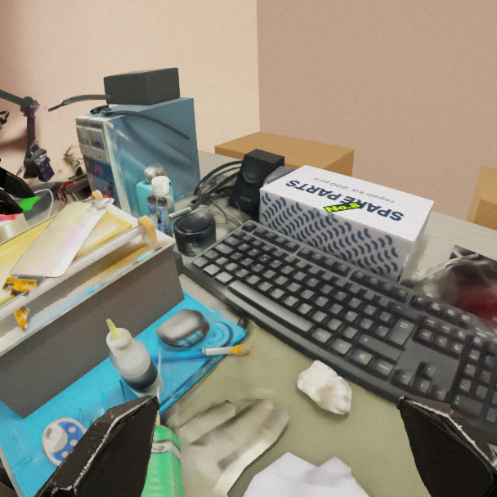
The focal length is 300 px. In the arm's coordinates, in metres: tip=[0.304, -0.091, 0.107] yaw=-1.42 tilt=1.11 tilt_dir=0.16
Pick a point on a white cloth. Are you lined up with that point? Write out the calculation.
White cloth: pixel (293, 479)
Going straight down, the gripper lands at: (278, 481)
Offset right in the image ≈ 0.012 m
Offset up in the image ≈ 0.002 m
Image right, in the arm's axes = (cos(yaw), sin(yaw)) = (cos(-1.42), sin(-1.42)) = (0.150, -0.989)
Image up, in the arm's axes = (-sin(yaw), cos(yaw)) = (0.989, 0.150)
Move = offset right × image right + offset up × image up = 0.012 × (0.150, -0.989) + 0.002 × (0.989, 0.150) = (0.004, -0.012) m
New position = tip + move = (0.304, -0.091) + (0.004, -0.012) = (0.308, -0.103) m
Distance to move = √(0.004² + (-0.012)²) = 0.013 m
Lined up (within 0.02 m)? 0.013 < 0.02, so yes
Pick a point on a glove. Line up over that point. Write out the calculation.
Glove: pixel (229, 436)
Going straight down, the gripper lands at: (278, 481)
Offset right in the image ≈ -0.040 m
Offset up in the image ≈ 0.041 m
Image right, in the arm's axes = (cos(yaw), sin(yaw)) = (cos(-1.42), sin(-1.42)) = (0.150, -0.989)
Image up, in the arm's axes = (-sin(yaw), cos(yaw)) = (0.989, 0.150)
Move = offset right × image right + offset up × image up = -0.040 × (0.150, -0.989) + 0.041 × (0.989, 0.150) = (0.035, 0.046) m
New position = tip + move = (0.304, -0.091) + (0.035, 0.046) = (0.339, -0.045) m
Distance to move = √(0.035² + 0.046²) = 0.058 m
Lined up before moving (within 0.02 m)? 0.058 ≥ 0.02, so no
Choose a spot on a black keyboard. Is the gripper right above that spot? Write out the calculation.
Black keyboard: pixel (339, 323)
Going straight down, the gripper lands at: (278, 481)
Offset right in the image ≈ 0.068 m
Offset up in the image ≈ 0.162 m
Image right, in the arm's axes = (cos(yaw), sin(yaw)) = (cos(-1.42), sin(-1.42)) = (0.150, -0.989)
Image up, in the arm's axes = (-sin(yaw), cos(yaw)) = (0.989, 0.150)
Move = offset right × image right + offset up × image up = 0.068 × (0.150, -0.989) + 0.162 × (0.989, 0.150) = (0.170, -0.043) m
New position = tip + move = (0.304, -0.091) + (0.170, -0.043) = (0.474, -0.134) m
Distance to move = √(0.170² + (-0.043)²) = 0.175 m
Lined up (within 0.02 m)? 0.175 ≥ 0.02, so no
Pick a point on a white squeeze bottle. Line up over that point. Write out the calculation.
White squeeze bottle: pixel (141, 377)
Going straight down, the gripper lands at: (278, 481)
Offset right in the image ≈ -0.114 m
Offset up in the image ≈ 0.073 m
Image right, in the arm's axes = (cos(yaw), sin(yaw)) = (cos(-1.42), sin(-1.42)) = (0.150, -0.989)
Image up, in the arm's axes = (-sin(yaw), cos(yaw)) = (0.989, 0.150)
Move = offset right × image right + offset up × image up = -0.114 × (0.150, -0.989) + 0.073 × (0.989, 0.150) = (0.055, 0.124) m
New position = tip + move = (0.304, -0.091) + (0.055, 0.124) = (0.359, 0.033) m
Distance to move = √(0.055² + 0.124²) = 0.136 m
Lined up before moving (within 0.02 m)? 0.136 ≥ 0.02, so no
